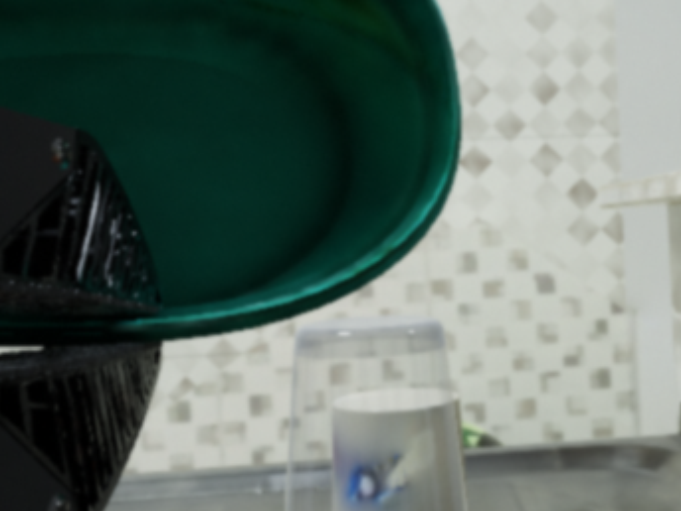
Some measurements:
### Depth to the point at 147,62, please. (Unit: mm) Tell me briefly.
The camera sees the point at 147,62 at a depth of 253 millimetres.

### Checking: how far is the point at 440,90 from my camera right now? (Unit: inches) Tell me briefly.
The distance from the camera to the point at 440,90 is 8.4 inches.

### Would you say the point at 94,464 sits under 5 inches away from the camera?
no

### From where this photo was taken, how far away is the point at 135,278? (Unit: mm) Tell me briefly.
The distance from the camera to the point at 135,278 is 182 millimetres.

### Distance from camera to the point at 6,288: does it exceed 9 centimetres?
yes

